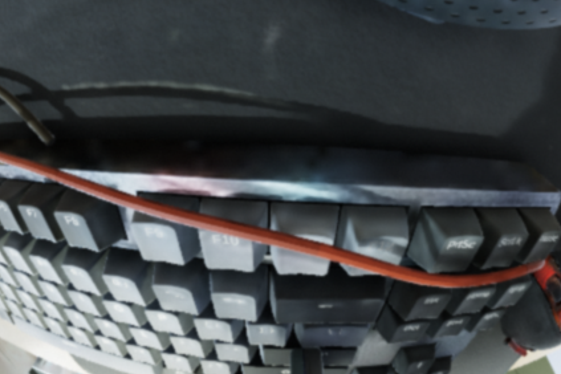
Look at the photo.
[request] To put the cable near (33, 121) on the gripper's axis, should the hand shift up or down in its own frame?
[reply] up
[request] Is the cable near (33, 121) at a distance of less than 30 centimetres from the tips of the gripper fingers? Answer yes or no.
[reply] yes
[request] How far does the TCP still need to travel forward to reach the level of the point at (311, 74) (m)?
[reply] 0.030 metres
